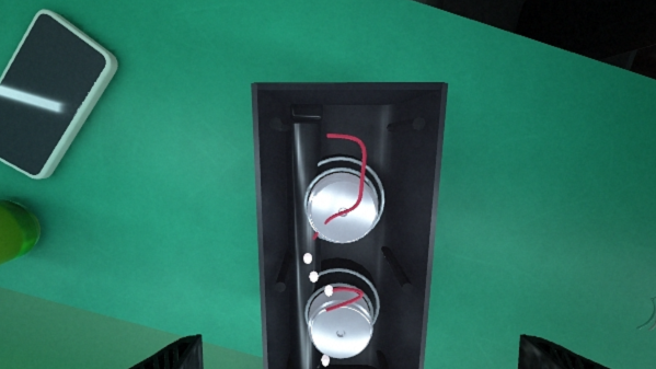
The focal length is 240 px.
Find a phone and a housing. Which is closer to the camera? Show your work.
Phone: at (52, 97), depth ≈ 22.6 cm
Housing: at (364, 308), depth ≈ 15.9 cm
Comparison: 15.9 < 22.6
Closer to the camera: housing
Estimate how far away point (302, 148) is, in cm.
15.7
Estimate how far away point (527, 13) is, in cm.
63.0
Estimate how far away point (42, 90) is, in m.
0.225
